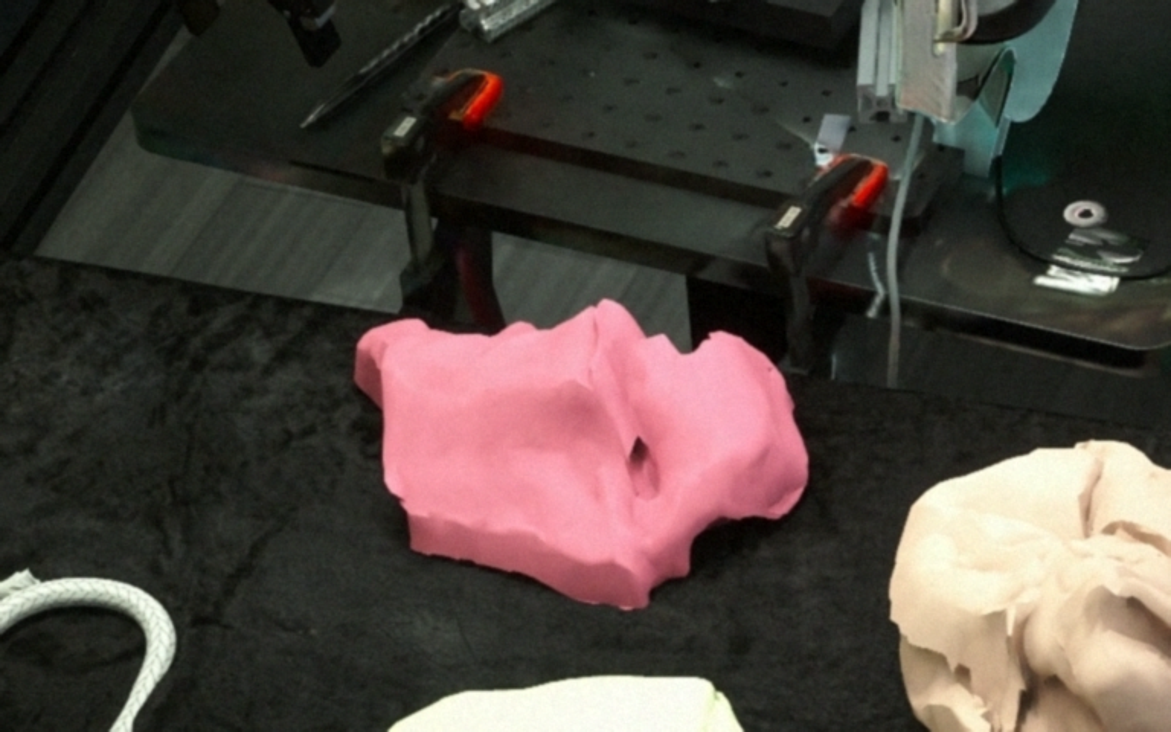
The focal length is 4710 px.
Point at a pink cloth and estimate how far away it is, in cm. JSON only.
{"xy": [534, 467], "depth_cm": 226.1}
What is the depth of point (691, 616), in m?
2.242
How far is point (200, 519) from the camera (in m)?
2.322
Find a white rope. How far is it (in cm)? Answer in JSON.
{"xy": [22, 595], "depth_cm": 227.4}
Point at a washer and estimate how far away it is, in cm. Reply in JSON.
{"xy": [1098, 214], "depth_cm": 241.3}
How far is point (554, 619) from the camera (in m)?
2.248
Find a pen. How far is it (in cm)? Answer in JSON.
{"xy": [348, 87], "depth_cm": 254.3}
